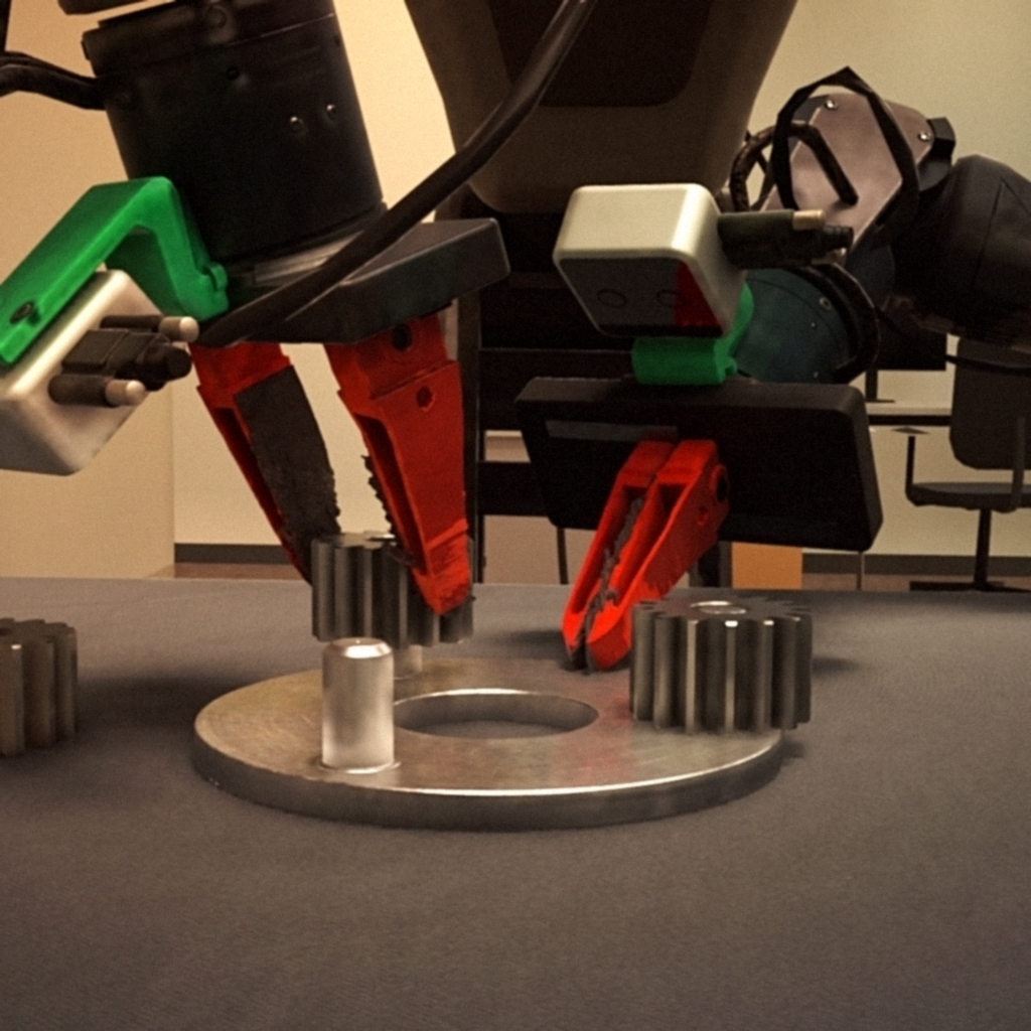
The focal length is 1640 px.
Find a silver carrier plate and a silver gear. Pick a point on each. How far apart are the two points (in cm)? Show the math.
Silver carrier plate: pixel (312, 762), depth ≈ 34.0 cm
Silver gear: pixel (752, 684), depth ≈ 36.8 cm
Difference in the image plane ≈ 9.6 cm
Depth difference = 36.8 − 34.0 = 2.8 cm
Distance = √(difference in the image plane² + depth difference²) = √(9.6² + 2.8²) = 10.0 cm
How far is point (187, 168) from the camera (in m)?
0.365
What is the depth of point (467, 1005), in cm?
23.6
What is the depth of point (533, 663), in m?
0.448
